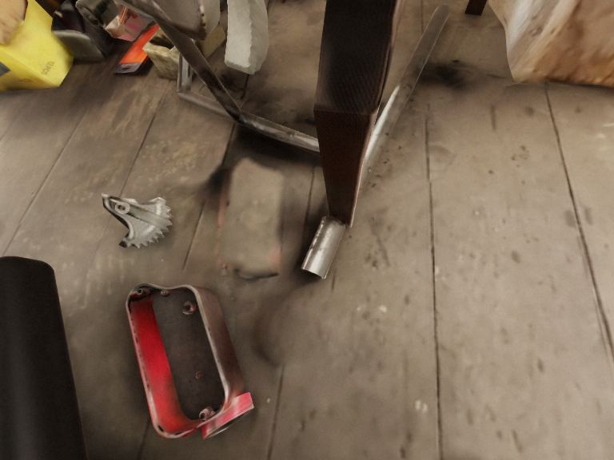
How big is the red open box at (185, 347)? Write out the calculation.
Actual span ≈ 17.6 cm
Edge pixels: (170, 285), (208, 437)
Apparent span = √((208 − 170)² + (437 − 285)²) = 157 px
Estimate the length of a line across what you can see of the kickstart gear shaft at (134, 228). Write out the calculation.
Actual span ≈ 6.8 cm
Edge pixels: (133, 246), (137, 202)
Apparent span = √((137 − 133)² + (246 − 202)²) = 44 px
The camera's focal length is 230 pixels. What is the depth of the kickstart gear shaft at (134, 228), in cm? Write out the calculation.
Distance from the camera = focal length × actual span / apparent span = 230 × 6.8 / 44 = 35.5 cm
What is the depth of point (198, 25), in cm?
16.5
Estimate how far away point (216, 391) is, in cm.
29.3
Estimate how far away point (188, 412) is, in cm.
29.0
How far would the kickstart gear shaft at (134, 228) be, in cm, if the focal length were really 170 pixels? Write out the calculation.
Distance from the camera = focal length × actual span / apparent span = 170 × 6.8 / 44 = 26.3 cm
